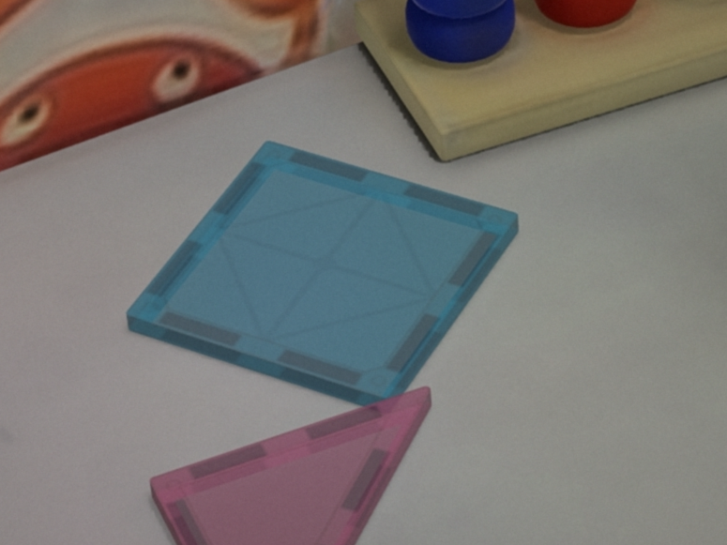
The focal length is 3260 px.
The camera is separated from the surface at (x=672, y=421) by 79.1 centimeters.
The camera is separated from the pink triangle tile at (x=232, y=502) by 77.2 centimeters.
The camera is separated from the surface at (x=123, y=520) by 77.7 centimeters.
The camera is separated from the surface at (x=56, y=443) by 79.8 centimeters.
